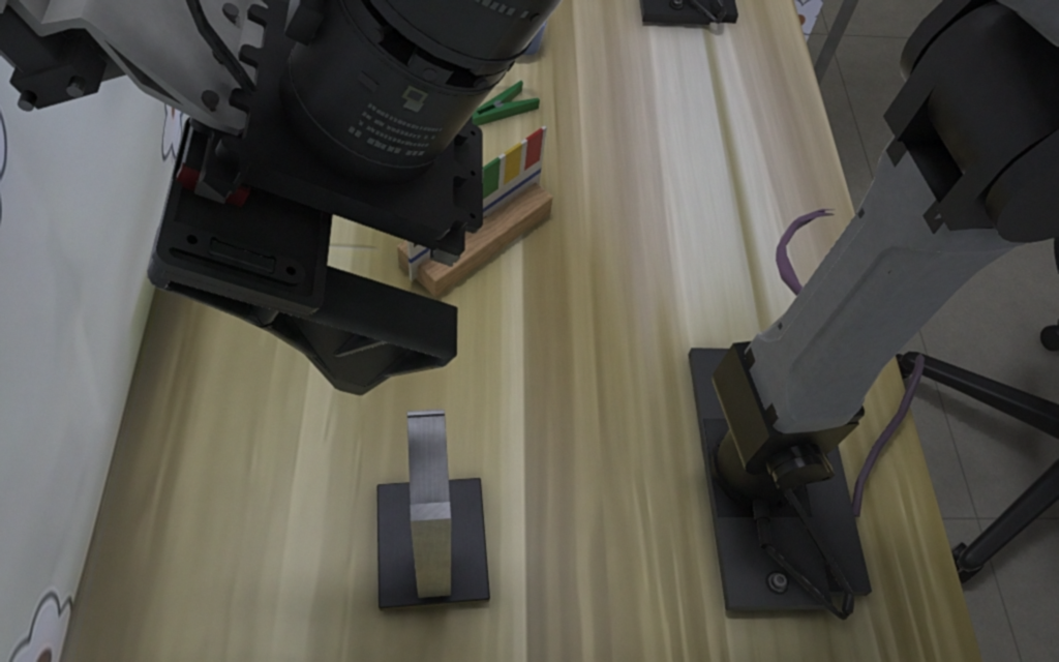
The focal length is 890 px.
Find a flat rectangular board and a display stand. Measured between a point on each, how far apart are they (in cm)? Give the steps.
Flat rectangular board: at (513, 169), depth ≈ 75.3 cm
Display stand: at (423, 546), depth ≈ 52.1 cm
Gap in the image plane ≈ 26.7 cm
Depth gap = 75.3 − 52.1 = 23.2 cm
Total distance = √(gap in the image plane² + depth gap²) = √(26.7² + 23.2²) = 35.4 cm
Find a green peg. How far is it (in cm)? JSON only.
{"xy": [498, 107], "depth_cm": 86.0}
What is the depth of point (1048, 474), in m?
1.396
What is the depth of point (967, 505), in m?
1.502
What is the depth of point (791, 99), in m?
0.915
